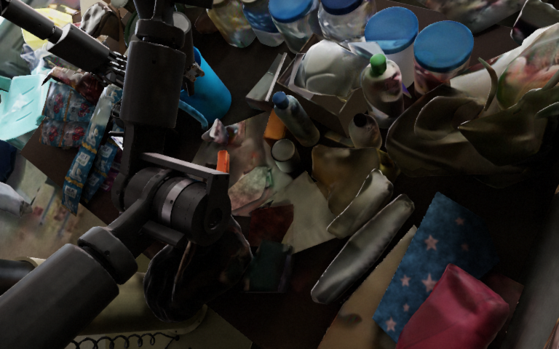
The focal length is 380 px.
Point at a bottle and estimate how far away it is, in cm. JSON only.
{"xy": [360, 137], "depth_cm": 77.0}
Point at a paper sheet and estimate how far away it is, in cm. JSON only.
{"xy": [316, 206], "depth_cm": 81.1}
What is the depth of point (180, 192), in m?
0.411
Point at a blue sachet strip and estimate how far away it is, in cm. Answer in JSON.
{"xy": [73, 188], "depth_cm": 105.9}
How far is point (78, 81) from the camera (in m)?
1.107
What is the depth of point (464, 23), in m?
0.863
